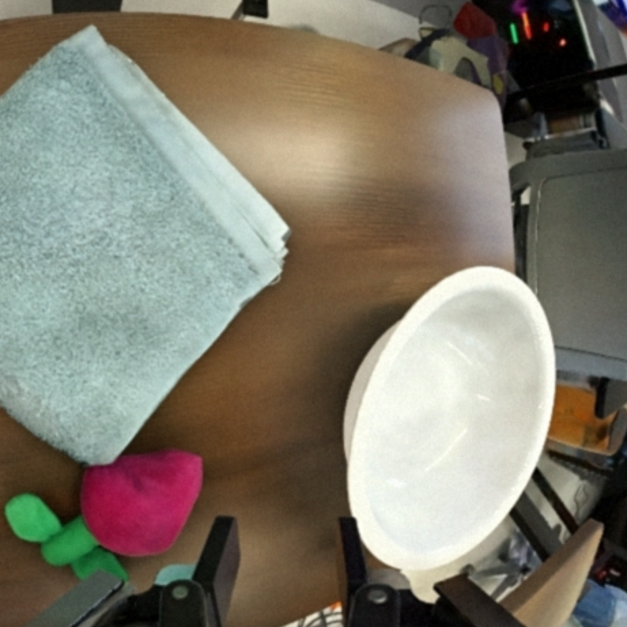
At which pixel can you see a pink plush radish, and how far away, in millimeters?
(138, 501), 175 millimeters

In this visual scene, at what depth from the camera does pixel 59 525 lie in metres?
0.17

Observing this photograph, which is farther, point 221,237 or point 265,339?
point 265,339

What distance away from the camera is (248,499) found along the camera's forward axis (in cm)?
24.8

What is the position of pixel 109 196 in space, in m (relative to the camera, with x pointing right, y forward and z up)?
(-0.097, 0.178, 0.057)

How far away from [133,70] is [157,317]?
12.7cm

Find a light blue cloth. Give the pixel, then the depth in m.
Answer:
(161, 235), 0.193 m

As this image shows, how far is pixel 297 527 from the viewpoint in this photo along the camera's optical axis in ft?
0.88

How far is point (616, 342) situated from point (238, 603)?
77.1 cm

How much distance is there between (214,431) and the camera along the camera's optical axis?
23.4 cm

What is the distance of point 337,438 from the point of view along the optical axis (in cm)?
27.9

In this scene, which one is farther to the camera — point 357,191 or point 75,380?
point 357,191

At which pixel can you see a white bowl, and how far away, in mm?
(479,361), 323 mm

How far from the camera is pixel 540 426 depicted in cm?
29.8

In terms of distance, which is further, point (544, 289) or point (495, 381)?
point (544, 289)

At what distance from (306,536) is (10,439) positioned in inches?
8.29

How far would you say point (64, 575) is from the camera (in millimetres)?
187

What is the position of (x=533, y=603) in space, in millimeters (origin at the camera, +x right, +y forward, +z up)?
(167, 226, -212)

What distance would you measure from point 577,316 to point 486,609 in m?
0.81

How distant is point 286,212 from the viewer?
0.25 metres
